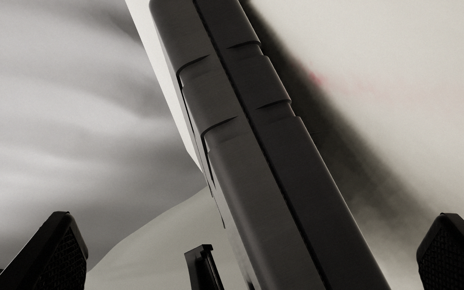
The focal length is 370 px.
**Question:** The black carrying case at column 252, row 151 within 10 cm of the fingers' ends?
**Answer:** yes

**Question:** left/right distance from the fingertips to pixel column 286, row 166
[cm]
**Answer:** right: 1.9 cm

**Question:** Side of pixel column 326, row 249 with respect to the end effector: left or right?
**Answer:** right

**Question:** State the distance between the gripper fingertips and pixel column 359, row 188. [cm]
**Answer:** approximately 15.2 cm

